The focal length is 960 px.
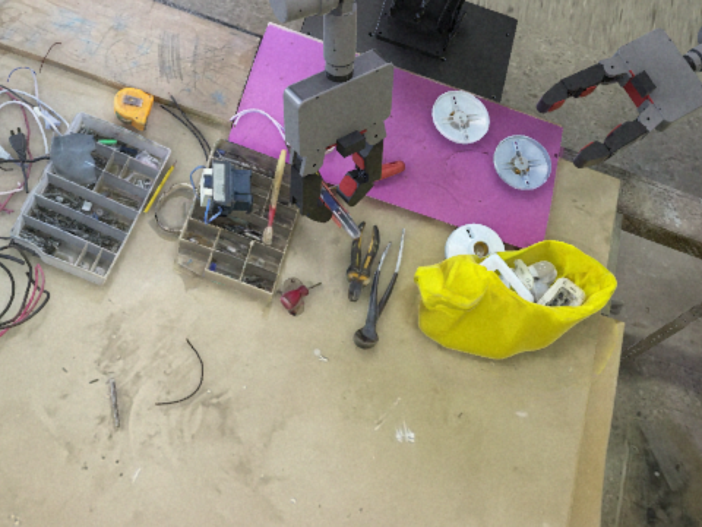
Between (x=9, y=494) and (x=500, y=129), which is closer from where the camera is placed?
(x=9, y=494)

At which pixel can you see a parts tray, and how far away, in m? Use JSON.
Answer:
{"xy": [65, 207], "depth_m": 1.615}

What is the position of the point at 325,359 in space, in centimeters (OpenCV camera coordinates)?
(-4.4, 16.6, 166.2)

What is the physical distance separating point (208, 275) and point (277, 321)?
0.143 meters

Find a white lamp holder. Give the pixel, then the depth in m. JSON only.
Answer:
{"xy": [538, 160], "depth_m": 1.869}

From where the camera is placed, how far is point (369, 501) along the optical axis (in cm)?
158.2

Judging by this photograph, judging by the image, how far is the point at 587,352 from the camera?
1.783m

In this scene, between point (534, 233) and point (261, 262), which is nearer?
point (261, 262)

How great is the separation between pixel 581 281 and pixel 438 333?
296 mm

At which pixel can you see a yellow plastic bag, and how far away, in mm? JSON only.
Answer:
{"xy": [478, 299], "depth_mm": 1617}

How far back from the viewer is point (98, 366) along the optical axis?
156.7cm

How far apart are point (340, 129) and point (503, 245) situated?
1.595 ft

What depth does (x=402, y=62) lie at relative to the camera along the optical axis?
7.646 feet

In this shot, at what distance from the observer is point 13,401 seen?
151.4 centimetres

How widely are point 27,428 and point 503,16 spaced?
158.4 centimetres

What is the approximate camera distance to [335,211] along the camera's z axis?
166.1cm

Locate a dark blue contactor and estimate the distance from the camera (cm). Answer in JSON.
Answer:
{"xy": [220, 185], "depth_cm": 163.7}

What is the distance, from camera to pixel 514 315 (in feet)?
5.390

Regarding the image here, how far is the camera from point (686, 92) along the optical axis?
1.843m

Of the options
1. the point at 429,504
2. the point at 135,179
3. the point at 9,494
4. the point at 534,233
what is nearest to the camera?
the point at 9,494

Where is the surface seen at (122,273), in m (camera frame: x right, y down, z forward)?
(-0.393, 0.016, 1.639)
